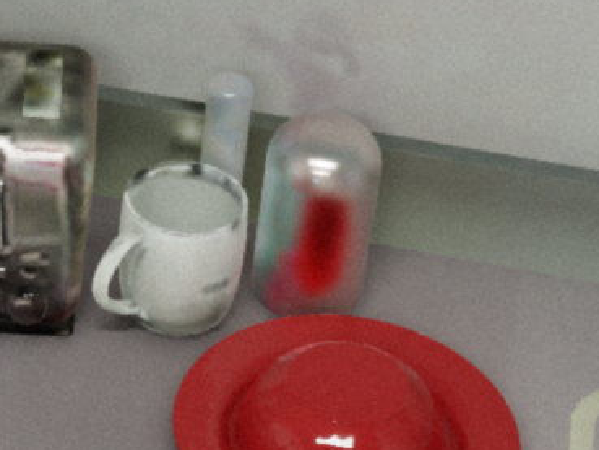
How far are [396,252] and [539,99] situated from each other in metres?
0.183

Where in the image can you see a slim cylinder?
(229, 85)

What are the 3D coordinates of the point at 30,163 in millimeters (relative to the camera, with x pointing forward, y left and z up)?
(1596, 198, 45)

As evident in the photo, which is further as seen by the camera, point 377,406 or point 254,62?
point 254,62

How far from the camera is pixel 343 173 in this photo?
1.655m

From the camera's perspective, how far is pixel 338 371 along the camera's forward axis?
1.595 meters

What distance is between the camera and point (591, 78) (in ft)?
5.671

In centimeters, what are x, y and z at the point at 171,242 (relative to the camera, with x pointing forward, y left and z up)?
(163.2, 9.6, -1.3)

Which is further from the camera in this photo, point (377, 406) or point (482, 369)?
point (482, 369)

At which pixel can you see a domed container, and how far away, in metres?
(299, 195), 1.663 metres

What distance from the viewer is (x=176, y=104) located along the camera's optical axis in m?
1.787

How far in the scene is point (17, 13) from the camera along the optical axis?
5.798 ft

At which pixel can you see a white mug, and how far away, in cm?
[184, 272], 164.7 cm

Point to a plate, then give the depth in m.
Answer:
(469, 397), 1.660 m

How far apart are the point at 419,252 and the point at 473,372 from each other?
0.177m

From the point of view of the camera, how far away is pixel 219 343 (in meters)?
1.672

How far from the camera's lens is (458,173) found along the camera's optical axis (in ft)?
5.826

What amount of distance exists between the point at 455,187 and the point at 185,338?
0.853ft

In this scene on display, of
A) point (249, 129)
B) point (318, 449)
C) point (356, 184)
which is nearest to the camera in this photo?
point (318, 449)

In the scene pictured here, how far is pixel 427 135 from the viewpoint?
1782 mm

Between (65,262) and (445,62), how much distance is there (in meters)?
0.346

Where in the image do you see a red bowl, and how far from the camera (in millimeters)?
(317, 429), 1552 millimeters
